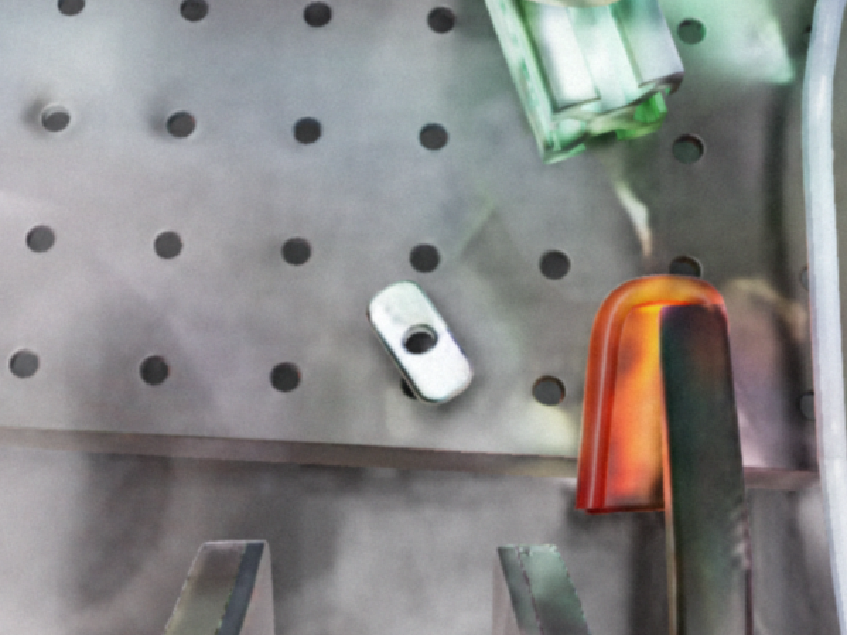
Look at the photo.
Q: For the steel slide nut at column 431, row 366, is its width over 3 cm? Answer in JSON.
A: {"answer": false}
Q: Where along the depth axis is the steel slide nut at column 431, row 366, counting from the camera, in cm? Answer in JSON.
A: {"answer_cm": 19}
